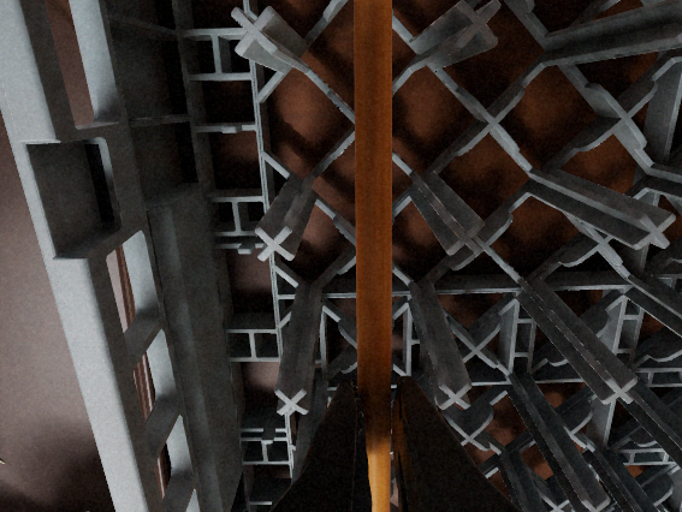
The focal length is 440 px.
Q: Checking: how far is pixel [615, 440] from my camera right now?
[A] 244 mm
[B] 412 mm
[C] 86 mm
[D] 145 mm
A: A
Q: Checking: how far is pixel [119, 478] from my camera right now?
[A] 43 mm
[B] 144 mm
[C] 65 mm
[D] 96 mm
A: B
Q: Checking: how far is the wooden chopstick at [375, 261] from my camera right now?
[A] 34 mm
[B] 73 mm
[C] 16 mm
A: B
